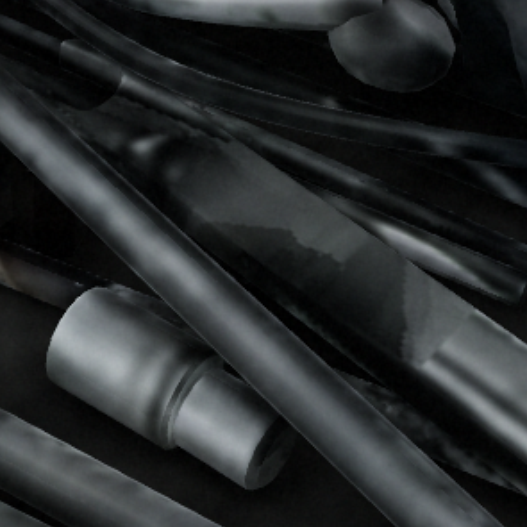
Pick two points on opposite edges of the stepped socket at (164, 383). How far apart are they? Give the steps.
Real span ≈ 3.8 cm
Endpoints: (59, 322), (289, 456)
Apparent span = √((289 − 59)² + (456 − 322)²) = 266 px
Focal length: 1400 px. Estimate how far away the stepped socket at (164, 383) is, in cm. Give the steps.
Distance from the camera = focal length × real span / apparent span = 1400 × 3.8 / 266 = 20.0 cm
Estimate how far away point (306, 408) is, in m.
0.178
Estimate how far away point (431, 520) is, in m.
0.166
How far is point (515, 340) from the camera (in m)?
0.207
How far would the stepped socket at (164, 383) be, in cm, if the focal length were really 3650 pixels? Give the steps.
Distance from the camera = focal length × real span / apparent span = 3650 × 3.8 / 266 = 52.1 cm
